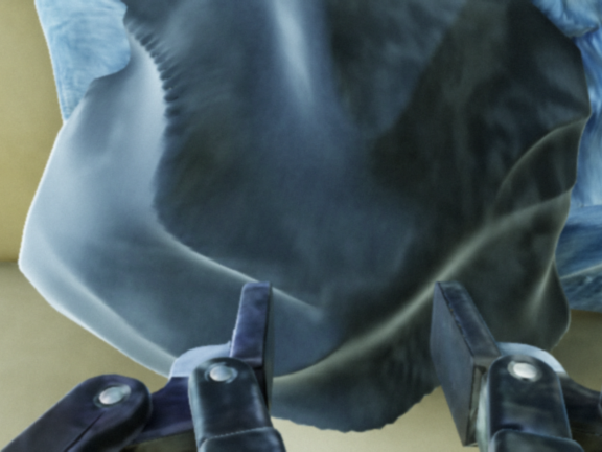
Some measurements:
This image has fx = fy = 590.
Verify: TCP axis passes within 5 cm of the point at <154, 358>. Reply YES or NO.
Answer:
NO
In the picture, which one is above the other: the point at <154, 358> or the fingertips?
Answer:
the fingertips
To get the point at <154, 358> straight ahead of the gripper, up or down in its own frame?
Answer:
down
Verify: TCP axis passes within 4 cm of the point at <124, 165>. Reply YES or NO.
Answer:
NO
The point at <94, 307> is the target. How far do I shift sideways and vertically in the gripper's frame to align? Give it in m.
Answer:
0.09 m to the left, then 0.03 m down
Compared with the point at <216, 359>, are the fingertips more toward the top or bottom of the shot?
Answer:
top
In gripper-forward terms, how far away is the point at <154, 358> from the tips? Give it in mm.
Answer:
40 mm
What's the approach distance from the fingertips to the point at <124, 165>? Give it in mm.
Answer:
53 mm
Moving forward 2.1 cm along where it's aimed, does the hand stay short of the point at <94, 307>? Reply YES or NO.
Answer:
YES
